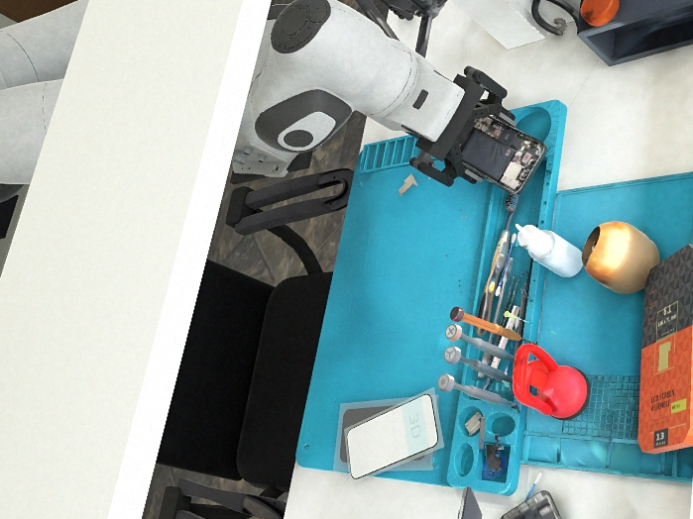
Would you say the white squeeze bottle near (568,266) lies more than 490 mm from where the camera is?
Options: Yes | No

Yes

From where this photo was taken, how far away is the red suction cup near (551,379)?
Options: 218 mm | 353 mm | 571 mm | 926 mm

926 mm

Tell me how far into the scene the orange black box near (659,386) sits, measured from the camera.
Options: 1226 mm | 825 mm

825 mm

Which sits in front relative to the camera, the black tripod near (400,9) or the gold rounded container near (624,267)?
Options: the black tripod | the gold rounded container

the gold rounded container

